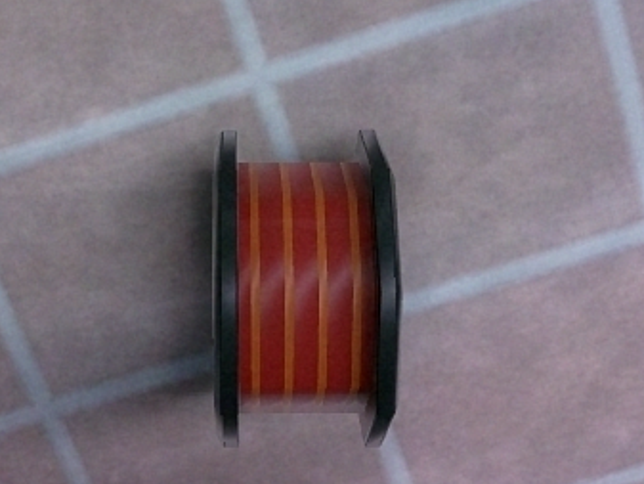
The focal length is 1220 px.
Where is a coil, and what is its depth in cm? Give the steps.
Location: (316, 234)
Edges: (212, 287), (403, 287)
Span in the image = 403 - 212 = 191 px
Real span ≈ 2.2 cm
Depth = focal length × real span / span in the image = 1220 × 2.2 / 191 = 14.1 cm
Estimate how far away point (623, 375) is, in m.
0.185
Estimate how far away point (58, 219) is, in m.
0.178
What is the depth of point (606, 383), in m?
0.185
